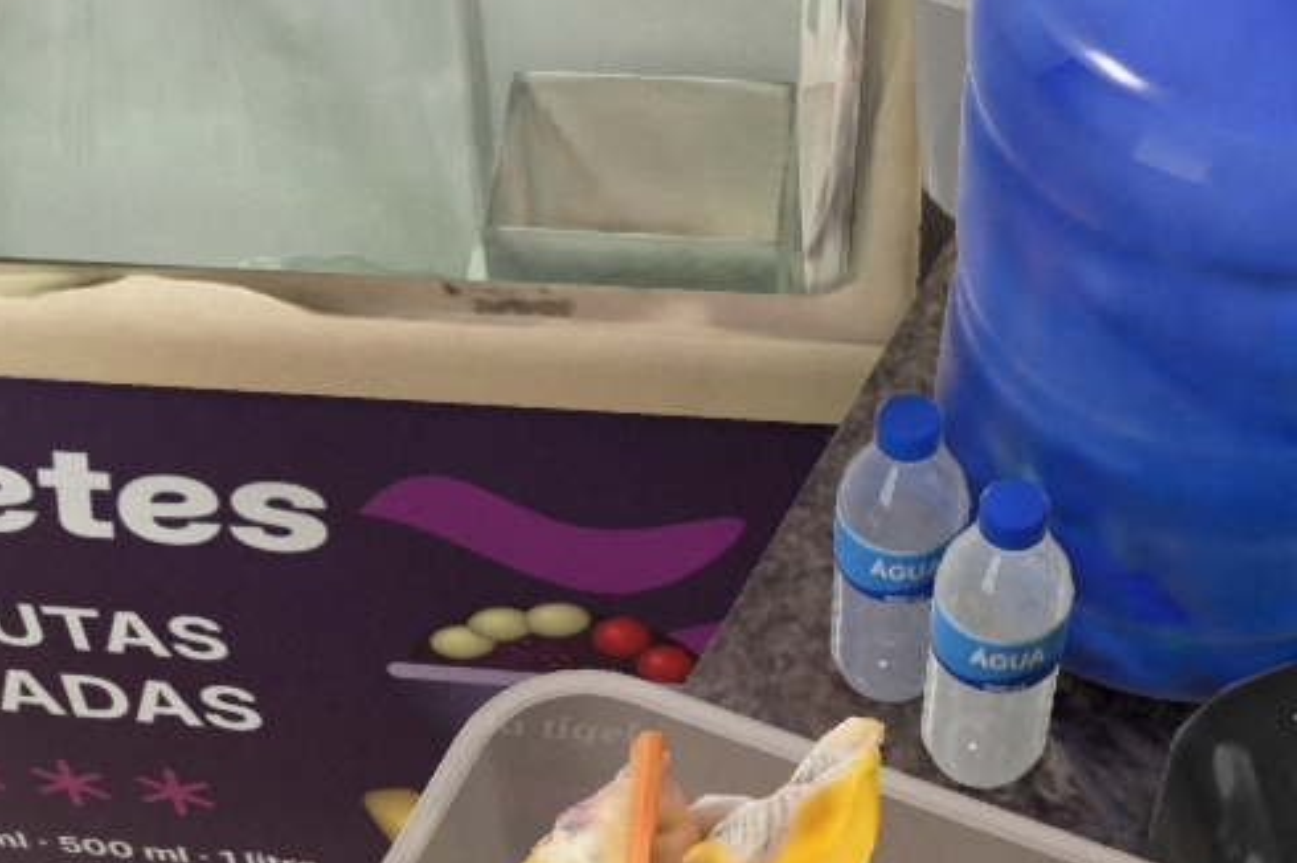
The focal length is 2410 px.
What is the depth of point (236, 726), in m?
1.874
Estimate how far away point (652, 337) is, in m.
1.457
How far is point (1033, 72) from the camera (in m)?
0.996
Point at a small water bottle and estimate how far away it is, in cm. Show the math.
Pixel: (1007, 700)
Opposite edges: (929, 651), (1058, 665)
Apparent span = sqrt((1058 - 929)**2 + (665 - 651)**2) = 130 px
Physical span ~ 6.0 cm
Depth = focal length * physical span / apparent span = 2410 * 6.0 / 130 = 111.2 cm
